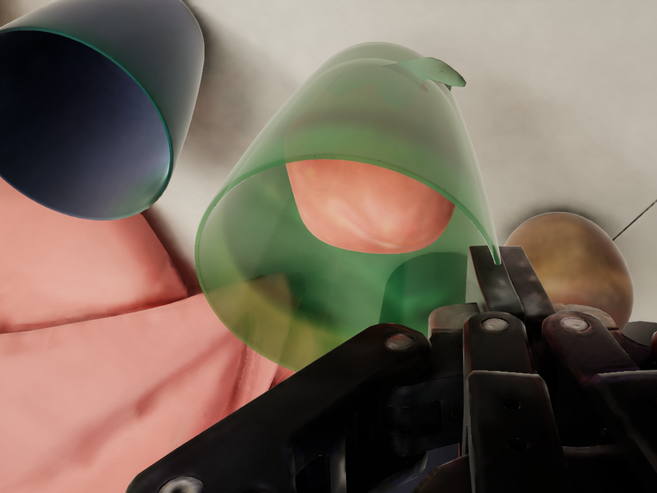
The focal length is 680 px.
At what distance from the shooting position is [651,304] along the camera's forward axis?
0.360 m

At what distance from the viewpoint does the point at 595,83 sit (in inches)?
11.16

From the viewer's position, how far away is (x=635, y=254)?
33.9 cm

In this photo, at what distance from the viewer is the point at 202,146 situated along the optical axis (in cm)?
33.9

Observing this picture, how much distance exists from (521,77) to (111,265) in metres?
0.214

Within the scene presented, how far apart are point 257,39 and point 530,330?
20.7cm

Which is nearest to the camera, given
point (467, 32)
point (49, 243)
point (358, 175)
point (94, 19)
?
point (358, 175)

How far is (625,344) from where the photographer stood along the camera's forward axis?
4.99 inches

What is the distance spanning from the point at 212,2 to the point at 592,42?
158 mm

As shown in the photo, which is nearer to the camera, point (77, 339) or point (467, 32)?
point (467, 32)

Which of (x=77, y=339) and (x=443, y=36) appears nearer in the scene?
(x=443, y=36)

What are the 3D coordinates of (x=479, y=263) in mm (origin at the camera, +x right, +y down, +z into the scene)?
(35, 4, 156)

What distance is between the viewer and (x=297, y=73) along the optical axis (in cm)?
30.4

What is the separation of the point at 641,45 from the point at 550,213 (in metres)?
0.087

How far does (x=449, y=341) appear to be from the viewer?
13.0 centimetres

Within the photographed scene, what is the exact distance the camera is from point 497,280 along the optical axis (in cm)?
14.8

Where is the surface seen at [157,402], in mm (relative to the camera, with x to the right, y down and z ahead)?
(-87, 79, 349)
